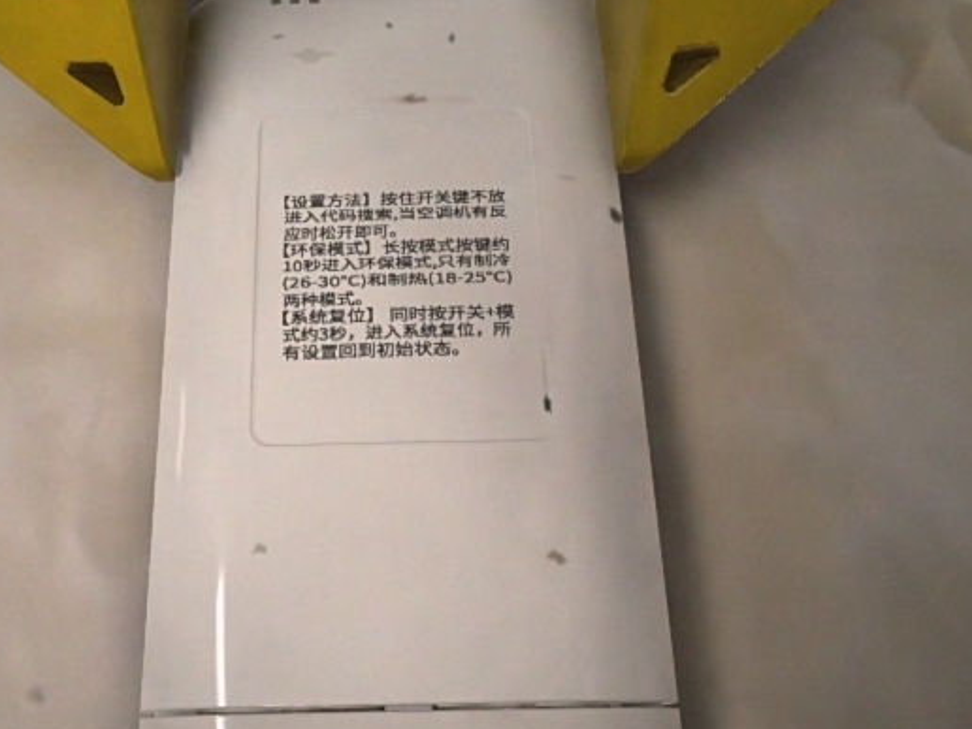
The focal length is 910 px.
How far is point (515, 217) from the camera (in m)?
0.10
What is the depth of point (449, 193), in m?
0.10
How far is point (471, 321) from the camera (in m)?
0.10
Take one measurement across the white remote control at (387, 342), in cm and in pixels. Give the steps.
Physical size ≈ 5.3 cm
Edges: (164, 346), (636, 338)
Size in pixels = √((636 − 164)² + (346 − 338)²) = 472 px
